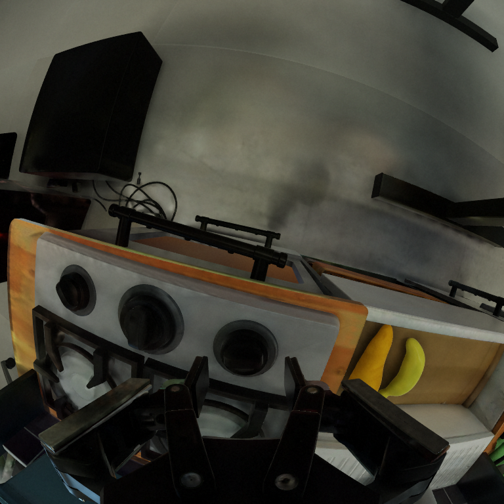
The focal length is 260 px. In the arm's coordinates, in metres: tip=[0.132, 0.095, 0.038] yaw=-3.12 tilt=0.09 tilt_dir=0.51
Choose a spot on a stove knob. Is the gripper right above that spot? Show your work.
Stove knob: at (251, 348)
Where the gripper would land: (249, 352)
Gap right in the picture ≈ 0.001 m
Gap up in the picture ≈ 0.004 m
Picture right, in the arm's axes = (cos(yaw), sin(yaw)) = (cos(-3.12), sin(-3.12)) = (-1.000, -0.022)
Picture up, in the arm's axes = (-sin(yaw), cos(yaw)) = (0.022, -1.000)
Move = gap right × picture right + gap up × picture up = 0.001 × (-1.000, -0.022) + 0.004 × (0.022, -1.000) = (-0.001, -0.004) m
New position = tip + move = (0.132, 0.095) + (-0.001, -0.004) = (0.131, 0.091) m
Distance to move = √((-0.001)² + (-0.004)²) = 0.004 m
Lined up (within 0.02 m)? 0.004 < 0.02, so yes
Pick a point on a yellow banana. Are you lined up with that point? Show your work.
Yellow banana: at (414, 357)
Where the gripper would land: (249, 352)
Gap right in the picture ≈ 0.191 m
Gap up in the picture ≈ -0.063 m
Picture right, in the arm's axes = (cos(yaw), sin(yaw)) = (cos(-3.12), sin(-3.12)) = (-1.000, -0.022)
Picture up, in the arm's axes = (-sin(yaw), cos(yaw)) = (0.022, -1.000)
Move = gap right × picture right + gap up × picture up = 0.191 × (-1.000, -0.022) + (-0.063) × (0.022, -1.000) = (-0.192, 0.059) m
New position = tip + move = (0.132, 0.095) + (-0.192, 0.059) = (-0.060, 0.154) m
Distance to move = √((-0.192)² + 0.059²) = 0.201 m
Lined up (within 0.02 m)? 0.201 ≥ 0.02, so no
